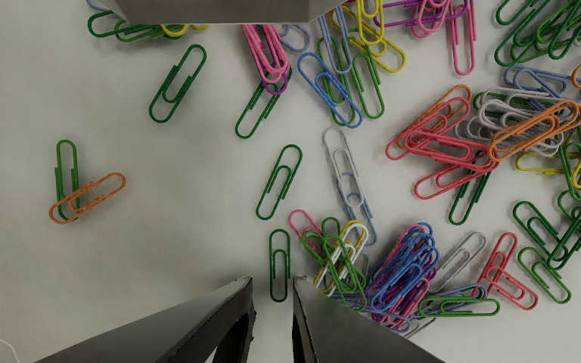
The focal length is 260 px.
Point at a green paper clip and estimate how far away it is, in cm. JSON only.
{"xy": [60, 184], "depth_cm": 9.6}
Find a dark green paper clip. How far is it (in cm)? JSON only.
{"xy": [288, 262], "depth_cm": 10.1}
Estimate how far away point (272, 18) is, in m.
0.024
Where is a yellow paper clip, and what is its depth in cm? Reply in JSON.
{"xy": [376, 42], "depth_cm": 8.4}
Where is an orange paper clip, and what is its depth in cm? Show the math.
Position in the image: (533, 122)
Endpoints: (489, 158), (577, 105)
Span in pixels = √((577 − 489)² + (158 − 105)²) = 103 px
Actual span ≈ 3.2 cm
Depth = focal length × actual span ÷ span in pixels = 260 × 3.2 ÷ 103 = 8.1 cm
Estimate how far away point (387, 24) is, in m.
0.085
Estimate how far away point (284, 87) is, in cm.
8.7
